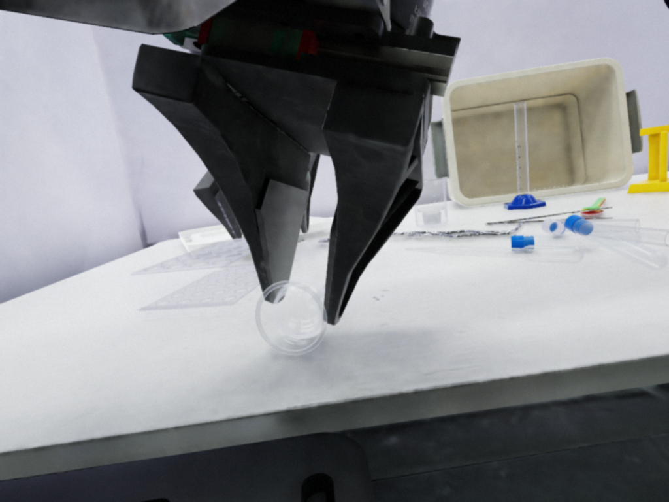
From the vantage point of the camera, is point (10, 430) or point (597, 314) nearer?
point (10, 430)

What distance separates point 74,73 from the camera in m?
0.663

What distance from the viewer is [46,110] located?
1.903 ft

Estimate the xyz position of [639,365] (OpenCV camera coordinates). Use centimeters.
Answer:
(11.1, 4.1, 13.6)

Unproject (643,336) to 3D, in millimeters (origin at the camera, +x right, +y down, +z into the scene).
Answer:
(123, 34, 150)

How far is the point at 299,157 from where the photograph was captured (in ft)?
0.590

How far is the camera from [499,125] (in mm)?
772

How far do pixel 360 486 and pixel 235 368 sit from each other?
0.114m

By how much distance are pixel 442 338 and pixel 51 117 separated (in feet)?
2.273

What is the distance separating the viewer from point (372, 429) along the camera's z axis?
13.5cm

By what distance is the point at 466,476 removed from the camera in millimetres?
91

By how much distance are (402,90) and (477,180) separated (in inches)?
29.77

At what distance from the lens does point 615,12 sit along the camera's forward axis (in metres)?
0.784

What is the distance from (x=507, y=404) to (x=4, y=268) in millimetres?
576

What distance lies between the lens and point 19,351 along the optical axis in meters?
0.232

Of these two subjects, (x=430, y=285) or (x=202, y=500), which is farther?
(x=430, y=285)

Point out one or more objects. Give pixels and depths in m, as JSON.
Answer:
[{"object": "clear graduated cylinder", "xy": [522, 152], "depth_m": 0.544}, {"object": "yellow test tube rack", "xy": [658, 184], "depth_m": 0.526}, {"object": "blue capped clear tube", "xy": [632, 252], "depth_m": 0.229}, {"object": "clear beaker", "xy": [436, 197], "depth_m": 0.478}]
